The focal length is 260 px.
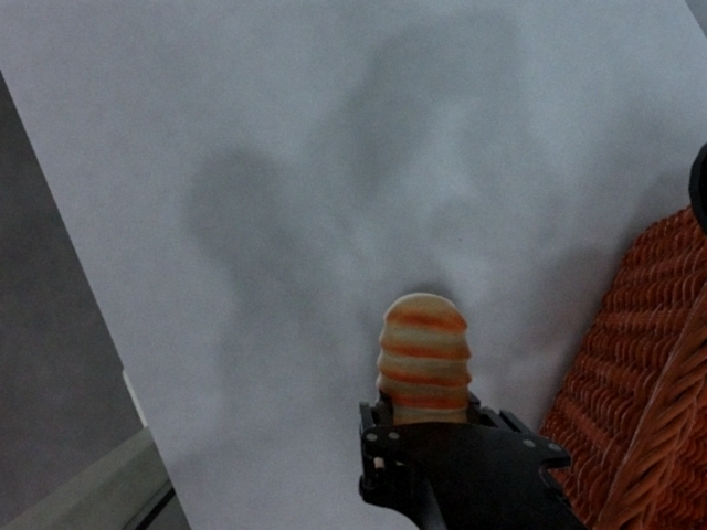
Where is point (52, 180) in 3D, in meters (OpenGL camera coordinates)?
(-0.276, 0.077, -0.238)

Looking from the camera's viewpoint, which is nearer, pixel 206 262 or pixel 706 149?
pixel 706 149

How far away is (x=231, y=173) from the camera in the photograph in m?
0.236

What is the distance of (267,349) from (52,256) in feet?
4.329

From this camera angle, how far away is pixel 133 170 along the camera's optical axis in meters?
0.237

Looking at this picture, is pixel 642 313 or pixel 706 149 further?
pixel 642 313

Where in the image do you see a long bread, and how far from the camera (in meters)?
[418,345], 0.164 meters

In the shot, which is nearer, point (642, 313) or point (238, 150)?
point (642, 313)

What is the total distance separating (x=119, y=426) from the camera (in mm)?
956

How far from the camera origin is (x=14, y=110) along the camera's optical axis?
1.021 metres

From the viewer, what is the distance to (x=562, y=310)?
0.739 feet

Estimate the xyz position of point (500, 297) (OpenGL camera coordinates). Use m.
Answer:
(0.128, -0.028, -0.227)

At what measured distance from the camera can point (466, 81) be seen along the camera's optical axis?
0.237 meters

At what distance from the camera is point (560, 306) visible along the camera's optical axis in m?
0.225

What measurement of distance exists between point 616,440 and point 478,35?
0.326 meters

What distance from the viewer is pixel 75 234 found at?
0.235 m

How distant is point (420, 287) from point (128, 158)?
28.9 centimetres

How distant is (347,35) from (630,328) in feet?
1.084
